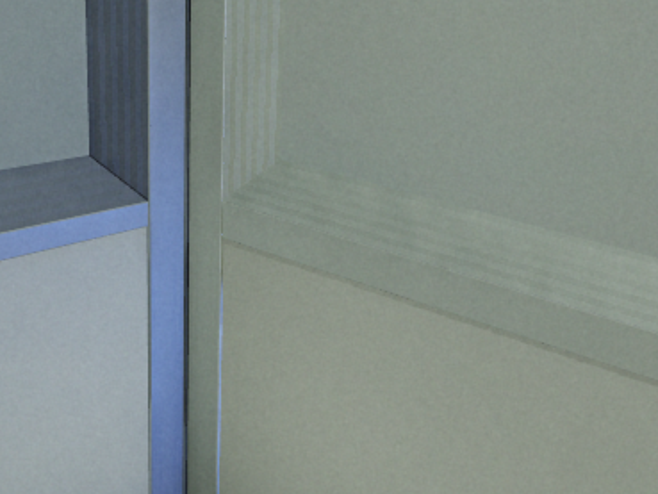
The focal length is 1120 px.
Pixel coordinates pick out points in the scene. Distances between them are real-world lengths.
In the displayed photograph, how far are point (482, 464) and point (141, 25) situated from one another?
0.656 feet

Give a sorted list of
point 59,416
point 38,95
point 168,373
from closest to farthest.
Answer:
point 38,95, point 59,416, point 168,373

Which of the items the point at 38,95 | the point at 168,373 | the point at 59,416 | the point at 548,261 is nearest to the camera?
the point at 548,261

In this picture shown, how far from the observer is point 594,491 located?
0.354 metres

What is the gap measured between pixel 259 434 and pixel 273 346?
41 mm

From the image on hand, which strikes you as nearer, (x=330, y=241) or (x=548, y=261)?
(x=548, y=261)

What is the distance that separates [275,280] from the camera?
0.428 meters

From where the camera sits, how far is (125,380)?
1.476 feet

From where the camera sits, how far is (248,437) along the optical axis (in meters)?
0.457

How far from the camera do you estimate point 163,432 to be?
0.471m

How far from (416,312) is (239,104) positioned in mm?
106

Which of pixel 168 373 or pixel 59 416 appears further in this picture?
pixel 168 373

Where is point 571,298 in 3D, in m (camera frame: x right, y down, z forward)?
(0.076, 0.016, 0.346)

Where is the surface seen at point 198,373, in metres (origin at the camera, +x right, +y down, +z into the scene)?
(-0.055, 0.053, 0.467)

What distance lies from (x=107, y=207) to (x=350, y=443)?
5.01 inches

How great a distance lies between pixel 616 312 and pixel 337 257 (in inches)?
4.26

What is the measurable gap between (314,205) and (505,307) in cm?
8.8

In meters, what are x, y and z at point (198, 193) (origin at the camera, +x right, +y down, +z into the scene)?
(-0.051, -0.021, 0.444)

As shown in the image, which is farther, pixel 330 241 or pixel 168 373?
pixel 168 373

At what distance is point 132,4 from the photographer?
41.1 centimetres

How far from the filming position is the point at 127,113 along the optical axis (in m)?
0.423

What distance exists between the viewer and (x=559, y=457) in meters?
0.360

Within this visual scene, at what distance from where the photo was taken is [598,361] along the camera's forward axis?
0.342 meters
